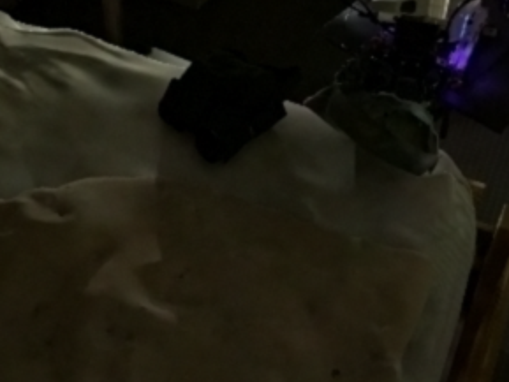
the grey cloth at pixel (358, 113) observed depth = 1.31m
the grey cloth at pixel (358, 113) maximum length = 0.21m
